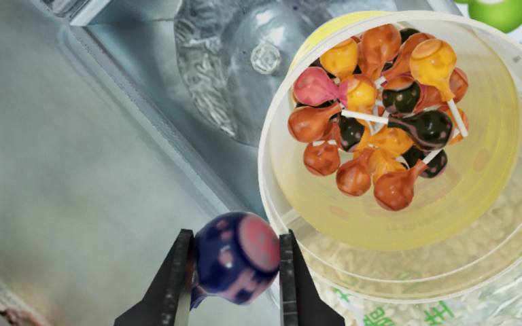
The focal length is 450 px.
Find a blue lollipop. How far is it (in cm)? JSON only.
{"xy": [234, 266], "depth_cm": 11.7}
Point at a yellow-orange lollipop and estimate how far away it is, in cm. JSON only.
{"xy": [433, 68], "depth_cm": 25.4}
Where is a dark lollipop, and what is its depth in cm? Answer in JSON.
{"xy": [421, 125], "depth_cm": 27.1}
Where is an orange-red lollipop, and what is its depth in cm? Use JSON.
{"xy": [398, 191], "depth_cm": 28.0}
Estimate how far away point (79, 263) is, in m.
0.28
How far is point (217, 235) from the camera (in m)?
0.12
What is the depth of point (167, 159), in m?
0.46
